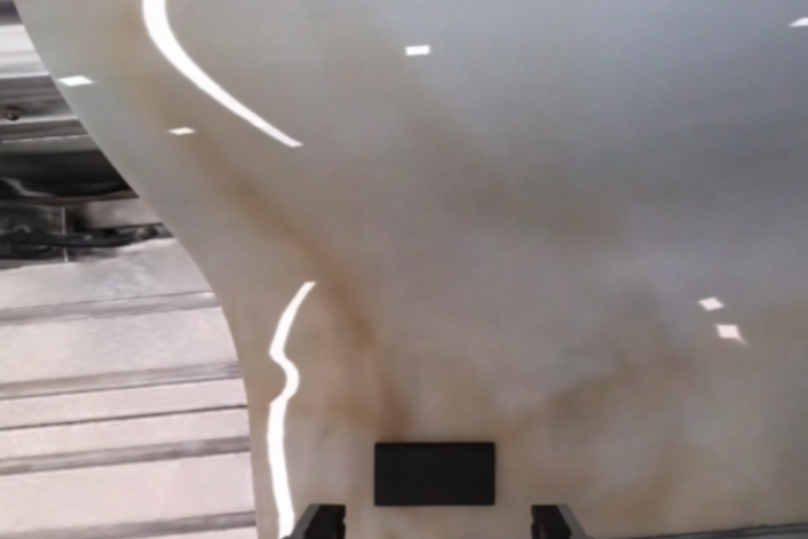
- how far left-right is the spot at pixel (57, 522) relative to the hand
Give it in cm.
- left: 20.3 centimetres
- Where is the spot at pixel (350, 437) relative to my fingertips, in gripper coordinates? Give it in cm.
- left: 4.7 centimetres, up: 1.8 centimetres, forward: 3.0 centimetres
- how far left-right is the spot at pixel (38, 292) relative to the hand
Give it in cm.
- left: 21.7 centimetres
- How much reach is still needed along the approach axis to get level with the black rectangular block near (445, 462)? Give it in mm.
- 26 millimetres
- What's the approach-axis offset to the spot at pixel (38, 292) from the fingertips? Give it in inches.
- 1.1 inches
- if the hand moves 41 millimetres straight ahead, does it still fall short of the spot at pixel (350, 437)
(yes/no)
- no
